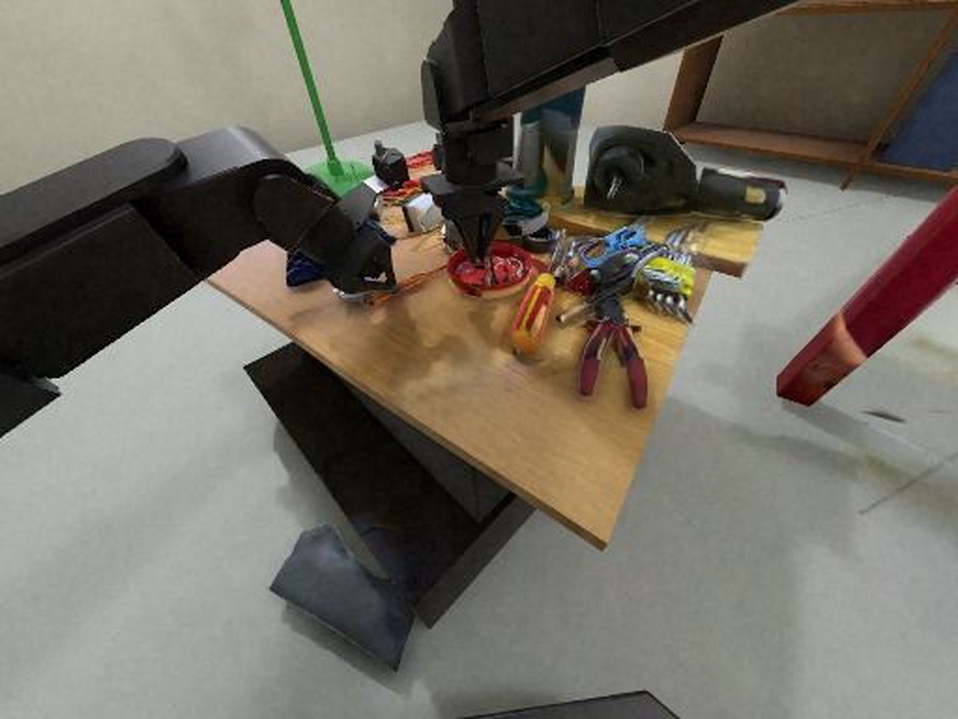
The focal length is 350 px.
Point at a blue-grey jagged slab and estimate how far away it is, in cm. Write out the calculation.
Location: (341, 600)
Endpoints: (291, 550), (411, 626)
Span in pixels = sqrt((411 - 291)^2 + (626 - 550)^2) = 142 px
Physical span ≈ 19.8 cm
Distance from the camera = focal length * physical span / span in pixels = 350 * 19.8 / 142 = 48.8 cm
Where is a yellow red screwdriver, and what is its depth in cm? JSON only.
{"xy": [522, 339], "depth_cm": 35.1}
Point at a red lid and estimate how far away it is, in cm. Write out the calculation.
Location: (455, 264)
Endpoints: (447, 269), (530, 269)
Span in pixels = 530 - 447 = 83 px
Physical span ≈ 11.3 cm
Distance from the camera = focal length * physical span / span in pixels = 350 * 11.3 / 83 = 47.7 cm
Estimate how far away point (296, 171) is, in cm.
26.3
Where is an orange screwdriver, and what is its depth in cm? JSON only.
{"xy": [378, 294], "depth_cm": 43.3}
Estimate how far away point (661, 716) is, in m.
0.238
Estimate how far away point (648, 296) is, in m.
0.418
